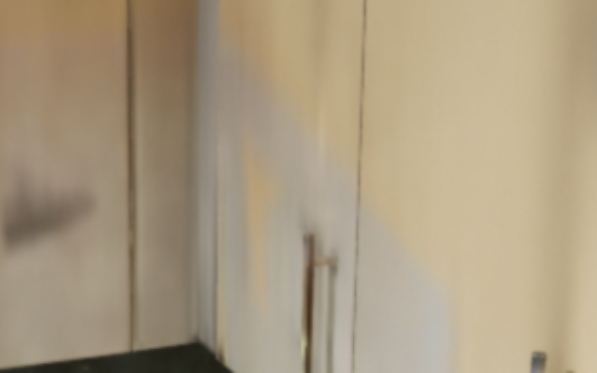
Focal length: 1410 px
Relative to point (376, 169), how far back does point (287, 356) sit? 0.22 m
Is point (325, 235) or point (114, 118) the nearer one? point (325, 235)
Next: point (110, 173) or point (372, 25), which is closer to the camera? point (372, 25)
what is distance of point (429, 133) to the camera 1.25 m
